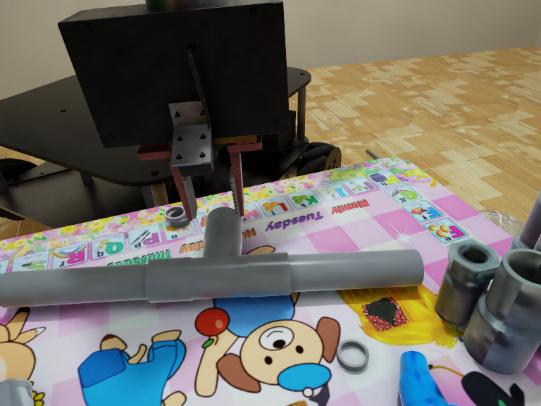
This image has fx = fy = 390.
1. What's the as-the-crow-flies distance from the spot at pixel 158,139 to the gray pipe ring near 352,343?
0.215 m.
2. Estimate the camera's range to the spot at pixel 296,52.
1.958 m.
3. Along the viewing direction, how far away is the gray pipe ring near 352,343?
0.302 m.
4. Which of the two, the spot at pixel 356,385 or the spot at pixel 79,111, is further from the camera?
The spot at pixel 79,111.
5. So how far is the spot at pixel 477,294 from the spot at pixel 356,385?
0.114 m.
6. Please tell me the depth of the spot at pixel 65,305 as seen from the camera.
0.346 m.
